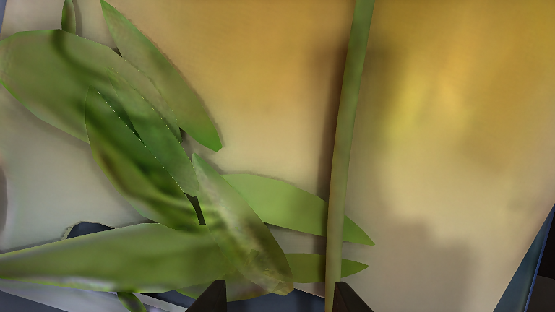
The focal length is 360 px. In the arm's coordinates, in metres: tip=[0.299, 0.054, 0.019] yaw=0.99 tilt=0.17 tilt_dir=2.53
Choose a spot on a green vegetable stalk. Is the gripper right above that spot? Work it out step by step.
Green vegetable stalk: pixel (363, 9)
Going straight down, the gripper lands at: (279, 246)
Gap right in the image ≈ 0.026 m
Gap up in the image ≈ 0.085 m
Image right, in the arm's axes = (cos(yaw), sin(yaw)) = (cos(0.99), sin(0.99)) = (0.549, 0.836)
Image up, in the arm's axes = (-sin(yaw), cos(yaw)) = (-0.836, 0.549)
Move = gap right * image right + gap up * image up = 0.026 * (0.549, 0.836) + 0.085 * (-0.836, 0.549) = (-0.057, 0.068) m
New position = tip + move = (0.299, 0.054) + (-0.057, 0.068) = (0.242, 0.122) m
Distance to move = sqrt((-0.057)^2 + 0.068^2) = 0.089 m
Lined up (within 0.02 m)? 0.089 >= 0.02, so no
